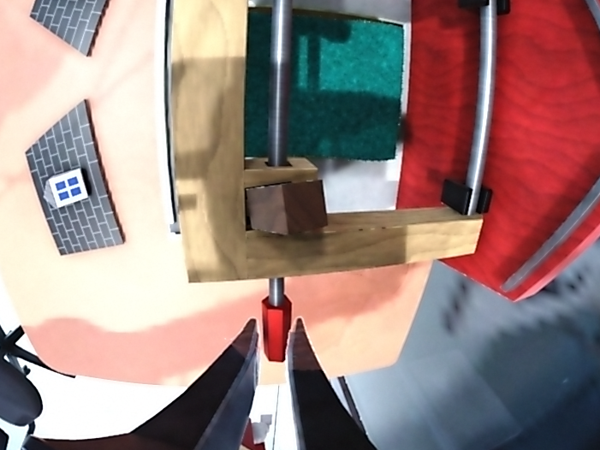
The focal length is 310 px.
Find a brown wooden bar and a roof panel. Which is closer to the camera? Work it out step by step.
Brown wooden bar: pixel (277, 202), depth ≈ 6.1 cm
Roof panel: pixel (64, 160), depth ≈ 18.4 cm
Compare the depths: 6.1 < 18.4
Closer: brown wooden bar
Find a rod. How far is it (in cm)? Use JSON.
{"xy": [280, 6], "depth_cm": 6.4}
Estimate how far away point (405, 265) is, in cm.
29.1
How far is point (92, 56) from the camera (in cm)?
16.6
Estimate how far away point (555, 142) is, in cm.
6.8
